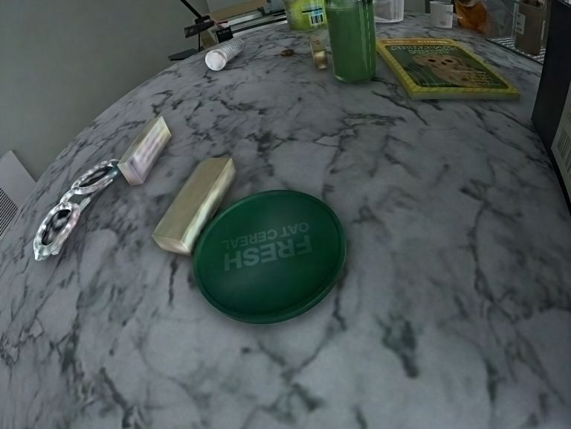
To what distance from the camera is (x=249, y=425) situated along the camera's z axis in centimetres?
10.0

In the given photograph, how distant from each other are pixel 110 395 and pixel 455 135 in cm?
28.8

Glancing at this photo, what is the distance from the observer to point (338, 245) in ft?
0.48

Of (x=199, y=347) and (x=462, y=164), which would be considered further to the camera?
(x=462, y=164)

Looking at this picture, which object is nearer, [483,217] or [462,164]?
[483,217]

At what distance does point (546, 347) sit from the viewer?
0.09 metres

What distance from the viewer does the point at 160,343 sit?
0.433ft

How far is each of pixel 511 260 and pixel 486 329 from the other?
44 mm

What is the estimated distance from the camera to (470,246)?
0.439 ft

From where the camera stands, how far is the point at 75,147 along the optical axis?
0.34m

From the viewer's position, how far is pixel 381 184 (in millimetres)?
177

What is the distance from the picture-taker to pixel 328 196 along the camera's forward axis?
17.8 centimetres

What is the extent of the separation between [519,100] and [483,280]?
232mm

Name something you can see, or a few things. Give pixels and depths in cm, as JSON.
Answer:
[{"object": "green round lid", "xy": [236, 251], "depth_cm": 15.7}, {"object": "small white cup", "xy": [442, 10], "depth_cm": 38.5}, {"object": "book", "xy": [437, 79], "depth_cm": 24.5}, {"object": "green bottle", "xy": [356, 31], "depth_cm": 23.5}, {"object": "wooden block", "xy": [201, 189], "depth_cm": 18.2}]

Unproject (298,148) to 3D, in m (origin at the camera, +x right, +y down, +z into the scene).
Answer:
(0.010, -0.050, 0.218)

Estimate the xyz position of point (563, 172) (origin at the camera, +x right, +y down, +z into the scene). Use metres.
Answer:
(0.195, -0.029, 0.135)

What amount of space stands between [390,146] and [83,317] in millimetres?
245

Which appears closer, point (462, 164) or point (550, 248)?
point (550, 248)
